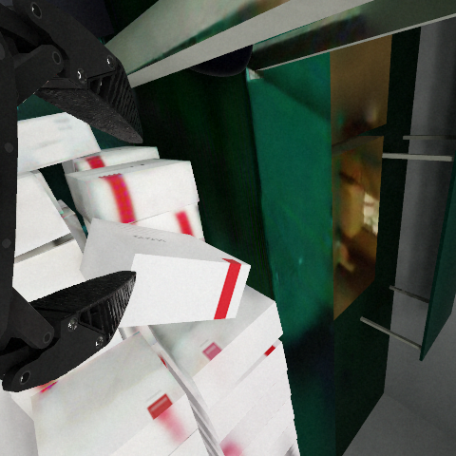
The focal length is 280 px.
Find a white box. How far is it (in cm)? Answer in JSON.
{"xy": [110, 183], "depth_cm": 31.6}
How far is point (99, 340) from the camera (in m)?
0.132
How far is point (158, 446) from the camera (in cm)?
28.3
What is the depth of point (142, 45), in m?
0.340
